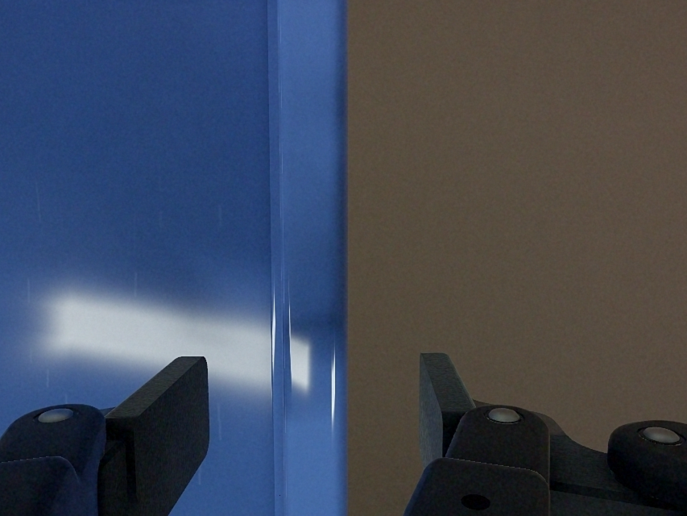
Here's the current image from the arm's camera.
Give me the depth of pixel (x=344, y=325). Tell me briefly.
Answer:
About 12.3 cm from the camera.
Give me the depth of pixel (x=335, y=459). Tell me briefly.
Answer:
About 12.5 cm from the camera.
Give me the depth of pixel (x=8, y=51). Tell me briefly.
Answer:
About 16.9 cm from the camera.
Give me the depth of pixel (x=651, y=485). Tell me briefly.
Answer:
About 6.2 cm from the camera.
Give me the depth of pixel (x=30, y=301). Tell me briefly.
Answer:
About 17.7 cm from the camera.
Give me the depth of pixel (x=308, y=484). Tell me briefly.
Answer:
About 12.7 cm from the camera.
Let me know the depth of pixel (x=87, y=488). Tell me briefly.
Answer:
I'd estimate 6.4 cm.
